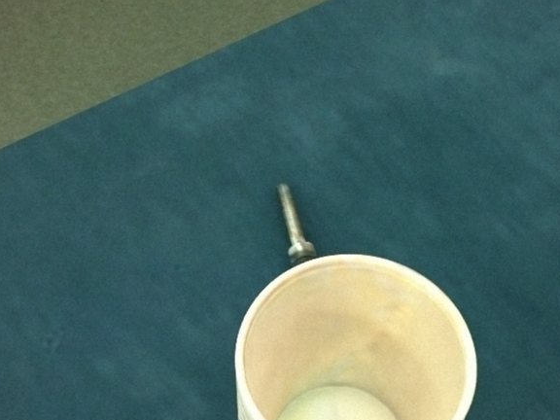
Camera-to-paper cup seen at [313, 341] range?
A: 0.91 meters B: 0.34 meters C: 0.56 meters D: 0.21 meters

B

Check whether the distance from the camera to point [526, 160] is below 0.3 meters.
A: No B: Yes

A

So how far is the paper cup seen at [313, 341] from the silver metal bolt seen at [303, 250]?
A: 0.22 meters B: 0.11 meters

B

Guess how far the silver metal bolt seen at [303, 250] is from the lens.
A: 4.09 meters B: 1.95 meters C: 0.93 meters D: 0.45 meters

D

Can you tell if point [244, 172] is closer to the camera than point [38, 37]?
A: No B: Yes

B

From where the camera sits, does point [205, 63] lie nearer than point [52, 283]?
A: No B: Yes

A

